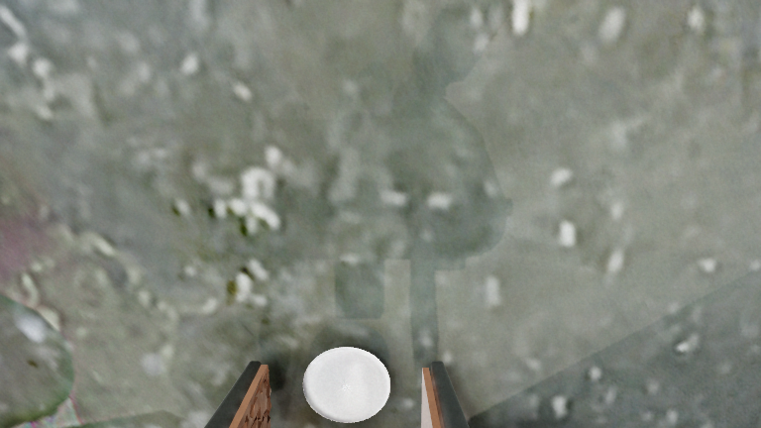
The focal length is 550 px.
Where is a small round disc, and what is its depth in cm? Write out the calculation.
Pixel: (362, 380)
Edge pixels: (303, 384), (390, 384)
Apparent span = 390 - 303 = 87 px
Actual span ≈ 2.7 cm
Depth = focal length × actual span / apparent span = 550 × 2.7 / 87 = 17.1 cm
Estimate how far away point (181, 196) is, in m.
0.16
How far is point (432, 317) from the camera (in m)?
0.17
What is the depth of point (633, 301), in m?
0.17
